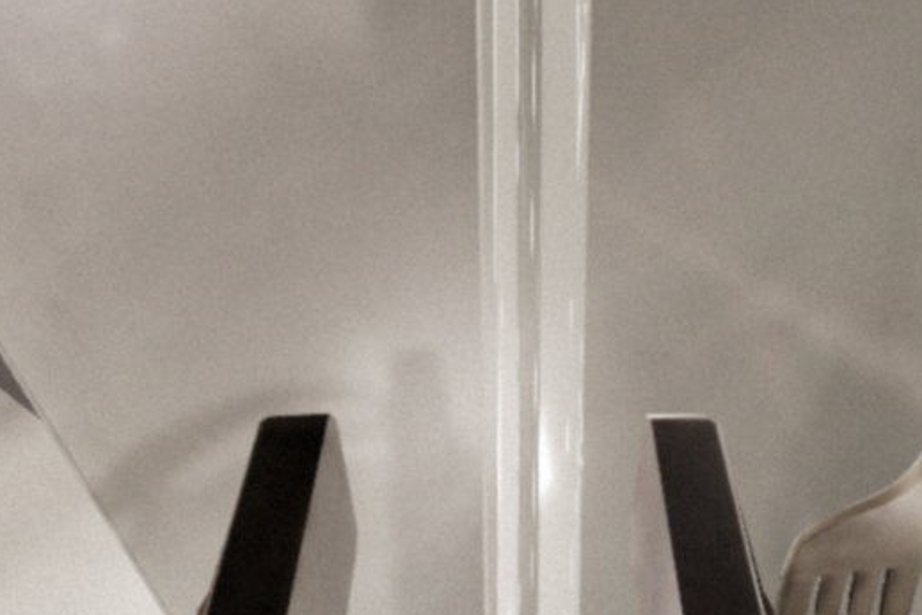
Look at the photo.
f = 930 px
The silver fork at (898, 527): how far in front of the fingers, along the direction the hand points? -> 1.1 inches forward.
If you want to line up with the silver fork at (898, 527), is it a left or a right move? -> Easy: right.
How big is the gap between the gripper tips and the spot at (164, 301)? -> approx 2.5 inches
